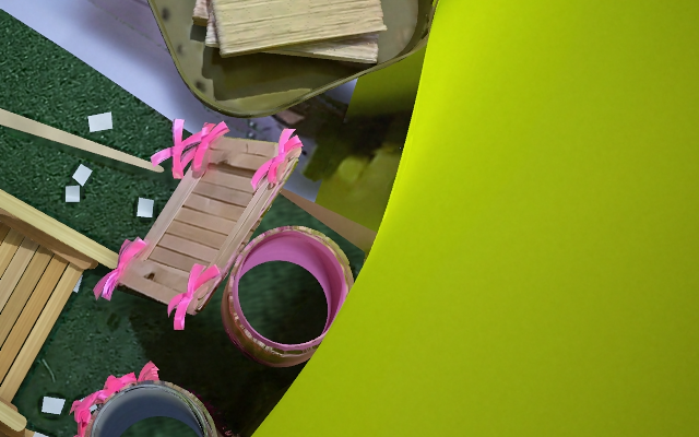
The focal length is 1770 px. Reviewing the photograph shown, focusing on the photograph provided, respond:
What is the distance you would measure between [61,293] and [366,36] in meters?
0.272

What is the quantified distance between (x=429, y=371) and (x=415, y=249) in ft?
0.374

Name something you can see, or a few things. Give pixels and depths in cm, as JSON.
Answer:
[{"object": "pink lined stick cup", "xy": [305, 240], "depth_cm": 99.2}, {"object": "pink bow", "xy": [178, 126], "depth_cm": 108.3}, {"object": "wooden stick cup", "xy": [119, 411], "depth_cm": 97.6}]

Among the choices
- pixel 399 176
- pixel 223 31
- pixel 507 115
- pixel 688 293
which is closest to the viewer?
pixel 688 293

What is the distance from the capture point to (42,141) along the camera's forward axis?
3.539 ft

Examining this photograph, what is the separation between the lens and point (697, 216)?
14.88 inches

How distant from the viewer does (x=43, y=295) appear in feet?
3.483

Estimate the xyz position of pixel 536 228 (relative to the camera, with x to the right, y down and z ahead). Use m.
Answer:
(0.051, 0.003, 0.480)

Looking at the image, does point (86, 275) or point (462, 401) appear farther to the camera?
point (86, 275)

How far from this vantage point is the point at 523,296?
44.6cm

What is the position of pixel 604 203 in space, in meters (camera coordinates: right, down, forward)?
(0.064, -0.004, 0.447)

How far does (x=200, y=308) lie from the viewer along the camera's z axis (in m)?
0.973

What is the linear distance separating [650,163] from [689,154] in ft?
0.068

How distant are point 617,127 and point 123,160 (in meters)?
0.630

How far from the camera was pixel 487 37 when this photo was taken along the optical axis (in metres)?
0.692

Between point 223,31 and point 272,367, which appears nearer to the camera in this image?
point 272,367

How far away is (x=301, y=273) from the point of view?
109.0 cm

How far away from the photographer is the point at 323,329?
3.566 feet
